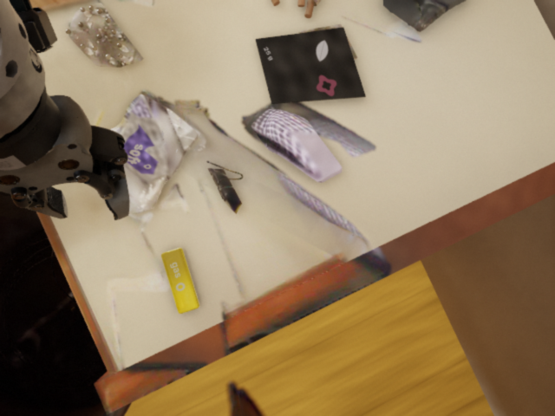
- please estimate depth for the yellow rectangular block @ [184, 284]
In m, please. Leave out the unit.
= 0.416
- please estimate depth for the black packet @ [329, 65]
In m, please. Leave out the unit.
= 0.459
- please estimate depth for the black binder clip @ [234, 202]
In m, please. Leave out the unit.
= 0.436
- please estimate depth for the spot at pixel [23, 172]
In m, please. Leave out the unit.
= 0.280
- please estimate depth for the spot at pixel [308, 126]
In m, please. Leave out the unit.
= 0.448
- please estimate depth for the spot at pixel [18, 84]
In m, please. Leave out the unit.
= 0.212
